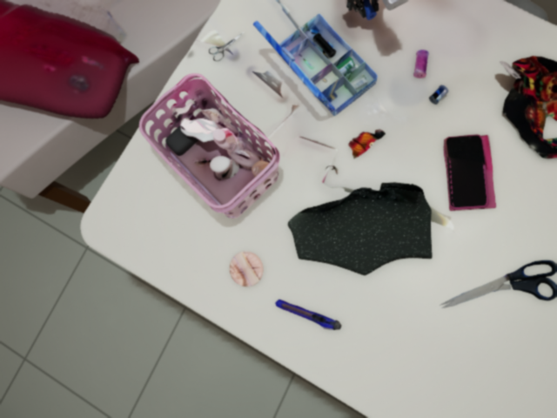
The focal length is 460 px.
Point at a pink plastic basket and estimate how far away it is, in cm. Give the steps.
Position in the image: (201, 97)
Edge pixels: (162, 95), (261, 195)
Size in the image = sqrt((261 - 162)^2 + (195 - 95)^2) = 141 px
Actual size ≈ 27.0 cm
Depth = focal length * actual size / size in the image = 460 * 27.0 / 141 = 88.1 cm
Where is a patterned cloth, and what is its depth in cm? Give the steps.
Position in the image: (531, 98)
Edge pixels: (528, 57), (528, 144)
Size in the image = 144 - 57 = 87 px
Actual size ≈ 18.2 cm
Depth = focal length * actual size / size in the image = 460 * 18.2 / 87 = 96.2 cm
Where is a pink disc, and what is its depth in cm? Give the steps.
Position in the image: (244, 264)
Edge pixels: (246, 250), (246, 286)
Size in the image = 286 - 250 = 36 px
Actual size ≈ 7.0 cm
Depth = focal length * actual size / size in the image = 460 * 7.0 / 36 = 89.4 cm
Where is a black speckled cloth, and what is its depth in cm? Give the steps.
Position in the image: (383, 235)
Edge pixels: (296, 249), (431, 213)
Size in the image = sqrt((431 - 296)^2 + (249 - 213)^2) = 140 px
Actual size ≈ 26.7 cm
Depth = focal length * actual size / size in the image = 460 * 26.7 / 140 = 87.7 cm
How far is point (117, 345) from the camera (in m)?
1.678
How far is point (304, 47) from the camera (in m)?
0.999
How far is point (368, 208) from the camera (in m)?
0.869
